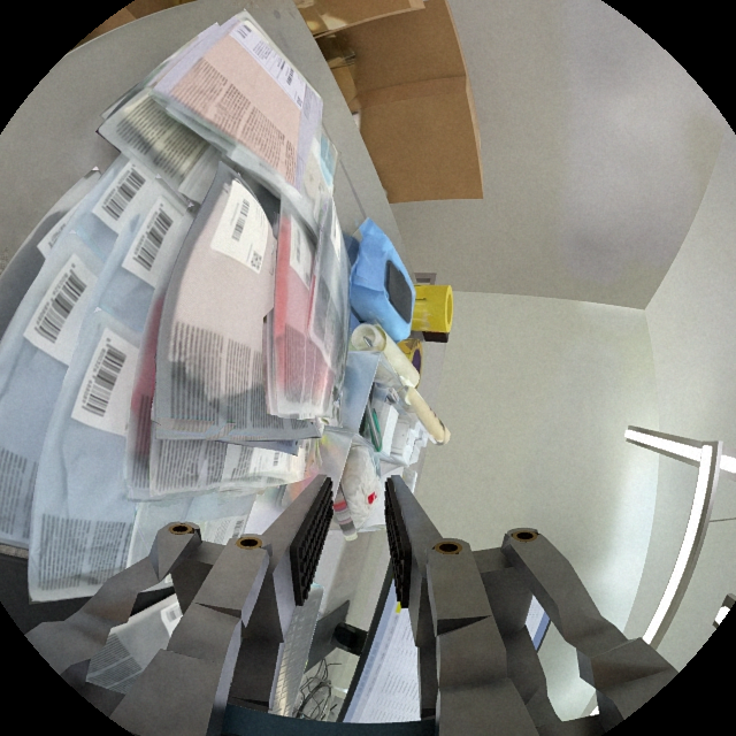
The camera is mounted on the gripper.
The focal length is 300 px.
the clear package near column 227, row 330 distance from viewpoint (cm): 16.2
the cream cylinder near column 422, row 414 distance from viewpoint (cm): 47.5
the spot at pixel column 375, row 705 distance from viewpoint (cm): 32.6
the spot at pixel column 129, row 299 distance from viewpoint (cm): 12.4
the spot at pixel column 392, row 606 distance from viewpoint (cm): 41.7
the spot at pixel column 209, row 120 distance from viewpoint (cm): 13.6
